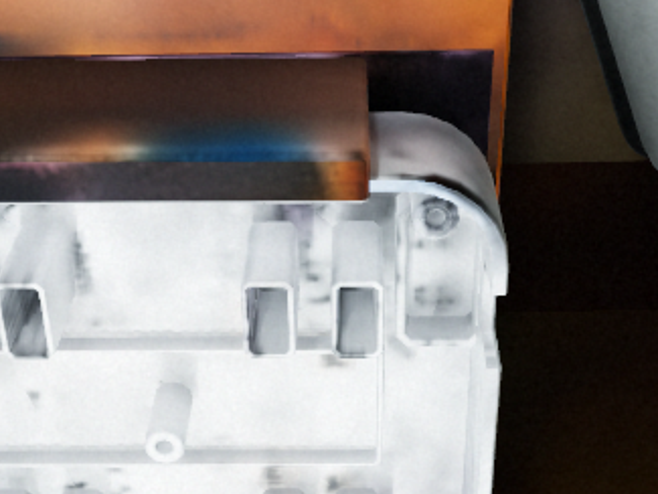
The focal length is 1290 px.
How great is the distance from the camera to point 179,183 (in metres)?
0.17

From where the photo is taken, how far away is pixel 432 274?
0.21 meters

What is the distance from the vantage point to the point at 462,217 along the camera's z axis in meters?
0.20

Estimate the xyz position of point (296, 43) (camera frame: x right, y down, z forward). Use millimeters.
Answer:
(-5, -30, 195)

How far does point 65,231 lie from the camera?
20.5 centimetres

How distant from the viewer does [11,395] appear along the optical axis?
0.22 meters

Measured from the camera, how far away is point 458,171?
0.594 feet

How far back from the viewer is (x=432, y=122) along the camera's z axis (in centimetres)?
19.3

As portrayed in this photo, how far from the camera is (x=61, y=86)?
18.6 centimetres

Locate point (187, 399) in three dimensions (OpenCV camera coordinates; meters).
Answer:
(-0.024, 0.026, 0.218)

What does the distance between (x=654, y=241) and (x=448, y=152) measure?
76.1cm

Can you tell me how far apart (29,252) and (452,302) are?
6.8cm

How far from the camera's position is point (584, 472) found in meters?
0.68

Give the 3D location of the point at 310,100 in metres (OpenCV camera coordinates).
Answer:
(-0.003, -0.020, 0.181)
